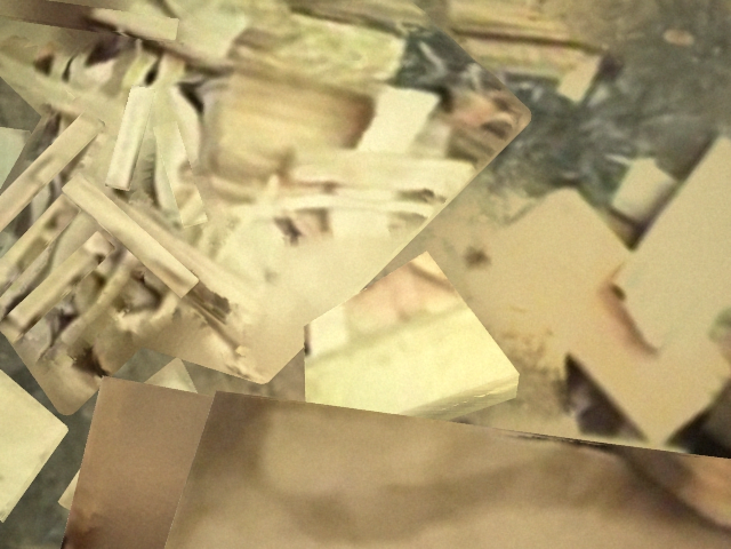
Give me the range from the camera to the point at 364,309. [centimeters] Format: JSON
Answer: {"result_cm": 64.0}
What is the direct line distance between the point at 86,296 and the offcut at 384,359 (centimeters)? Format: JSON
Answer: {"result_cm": 7.8}
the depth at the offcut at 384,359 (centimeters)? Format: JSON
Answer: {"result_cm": 63.6}
